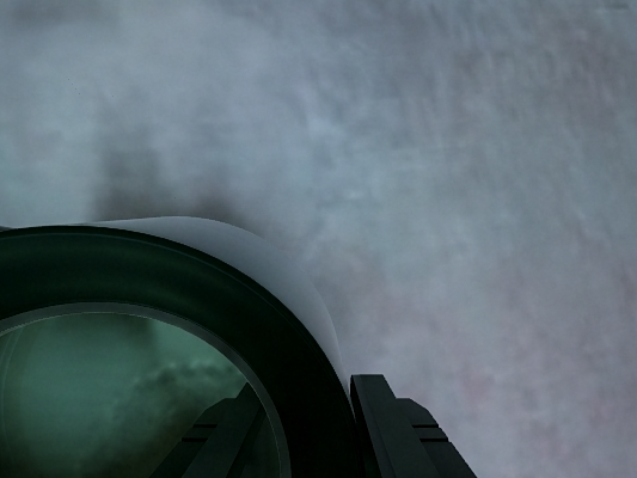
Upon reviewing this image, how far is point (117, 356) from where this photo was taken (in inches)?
3.49

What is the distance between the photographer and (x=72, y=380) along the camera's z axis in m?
0.086

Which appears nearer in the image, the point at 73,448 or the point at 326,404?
the point at 326,404

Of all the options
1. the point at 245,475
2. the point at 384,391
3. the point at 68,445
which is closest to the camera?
the point at 245,475

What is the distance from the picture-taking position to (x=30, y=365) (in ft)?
0.278

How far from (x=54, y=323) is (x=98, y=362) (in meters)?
0.016

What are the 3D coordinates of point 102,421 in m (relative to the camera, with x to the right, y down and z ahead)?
(-0.060, 0.051, 0.087)

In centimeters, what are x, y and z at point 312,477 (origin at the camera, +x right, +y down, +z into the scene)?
(-0.1, 3.6, 4.7)

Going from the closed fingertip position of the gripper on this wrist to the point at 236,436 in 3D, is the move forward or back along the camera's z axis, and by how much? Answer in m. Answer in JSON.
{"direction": "back", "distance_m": 0.019}

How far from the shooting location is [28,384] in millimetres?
84

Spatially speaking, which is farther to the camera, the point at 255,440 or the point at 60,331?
the point at 60,331

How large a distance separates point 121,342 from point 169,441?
31 millimetres

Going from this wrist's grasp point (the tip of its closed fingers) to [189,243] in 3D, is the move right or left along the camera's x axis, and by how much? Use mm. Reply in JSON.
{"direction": "left", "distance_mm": 19}

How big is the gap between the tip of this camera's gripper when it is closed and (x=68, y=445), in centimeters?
7.3

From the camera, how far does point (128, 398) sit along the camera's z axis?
0.088m

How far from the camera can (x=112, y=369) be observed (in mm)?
88

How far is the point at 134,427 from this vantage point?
8.8cm

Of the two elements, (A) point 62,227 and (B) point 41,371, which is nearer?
(A) point 62,227

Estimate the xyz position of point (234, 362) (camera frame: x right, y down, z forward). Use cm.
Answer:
(-1.3, 2.0, 4.9)

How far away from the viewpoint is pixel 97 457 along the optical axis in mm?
86

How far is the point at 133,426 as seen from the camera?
8.8 centimetres

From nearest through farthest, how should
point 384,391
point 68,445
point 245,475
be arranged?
point 245,475
point 384,391
point 68,445

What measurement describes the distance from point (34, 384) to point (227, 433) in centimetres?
7.6

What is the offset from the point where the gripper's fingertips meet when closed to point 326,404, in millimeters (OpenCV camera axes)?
(1, -15, -16)

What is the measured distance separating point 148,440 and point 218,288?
0.074m
